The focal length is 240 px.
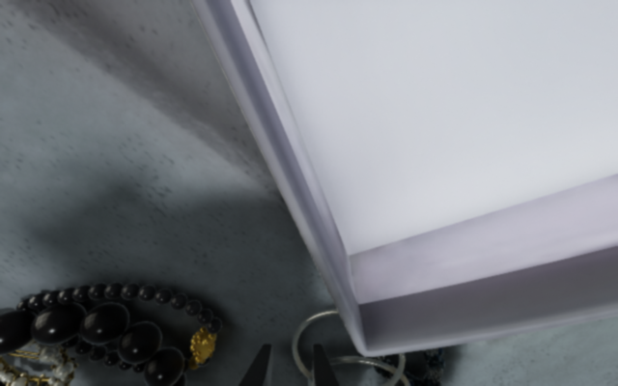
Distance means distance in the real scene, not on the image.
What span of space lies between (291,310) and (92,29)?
0.12 m

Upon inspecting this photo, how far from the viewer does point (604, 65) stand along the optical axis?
6.9cm

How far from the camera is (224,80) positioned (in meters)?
0.07

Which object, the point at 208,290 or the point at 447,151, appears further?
the point at 208,290

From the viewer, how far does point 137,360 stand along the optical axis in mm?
98

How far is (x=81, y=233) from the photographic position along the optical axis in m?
0.09

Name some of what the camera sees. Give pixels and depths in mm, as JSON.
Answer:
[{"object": "large black bead bracelet", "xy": [140, 335], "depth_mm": 99}, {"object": "small black bead bracelet", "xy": [200, 340], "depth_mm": 103}, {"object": "silver hoop", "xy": [308, 321], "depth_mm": 108}]

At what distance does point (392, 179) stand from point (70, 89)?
0.343 ft

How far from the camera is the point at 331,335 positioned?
0.379 ft

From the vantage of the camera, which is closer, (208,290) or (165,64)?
(165,64)

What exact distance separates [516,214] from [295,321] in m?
0.10

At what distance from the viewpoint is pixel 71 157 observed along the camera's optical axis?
0.08 metres

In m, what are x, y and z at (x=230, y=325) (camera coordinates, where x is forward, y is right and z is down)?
(0.112, -0.036, 0.061)

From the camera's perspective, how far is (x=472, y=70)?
0.07 meters

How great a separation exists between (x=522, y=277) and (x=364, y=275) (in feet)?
0.14

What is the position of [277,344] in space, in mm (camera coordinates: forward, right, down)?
(117, -15, 73)

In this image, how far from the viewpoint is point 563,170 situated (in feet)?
0.27
